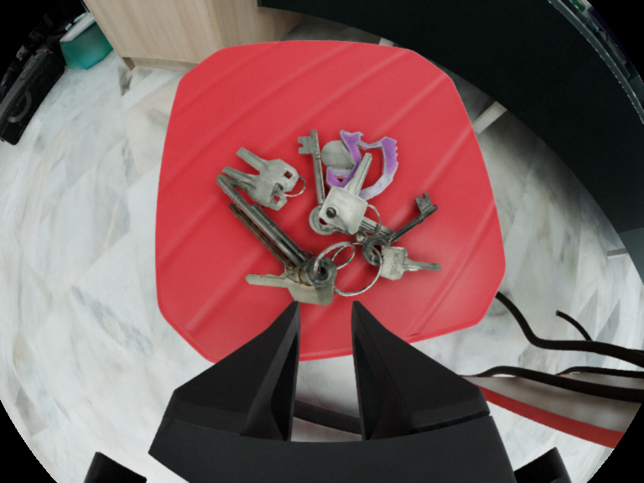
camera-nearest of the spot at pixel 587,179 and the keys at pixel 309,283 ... keys at pixel 309,283
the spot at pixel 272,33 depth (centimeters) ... 63.3
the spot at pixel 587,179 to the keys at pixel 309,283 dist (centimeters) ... 98.1
